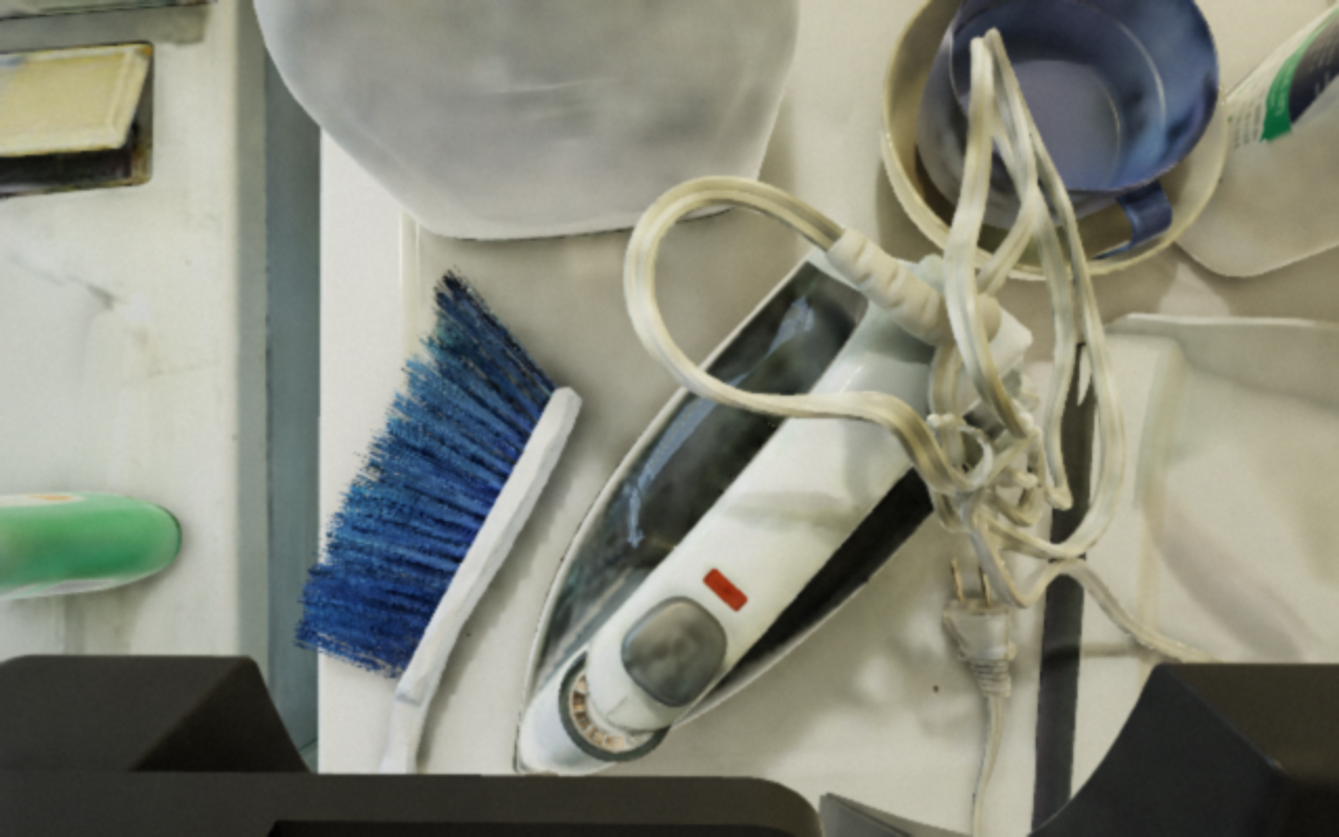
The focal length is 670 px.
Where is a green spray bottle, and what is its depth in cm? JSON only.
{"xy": [34, 555], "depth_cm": 30.9}
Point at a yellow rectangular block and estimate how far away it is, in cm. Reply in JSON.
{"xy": [88, 97], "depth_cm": 40.4}
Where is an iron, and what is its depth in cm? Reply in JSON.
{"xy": [812, 509], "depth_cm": 17.8}
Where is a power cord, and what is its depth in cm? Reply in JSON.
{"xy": [961, 618], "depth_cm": 28.5}
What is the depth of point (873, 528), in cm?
24.6
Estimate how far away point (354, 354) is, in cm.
31.6
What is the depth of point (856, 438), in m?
0.179
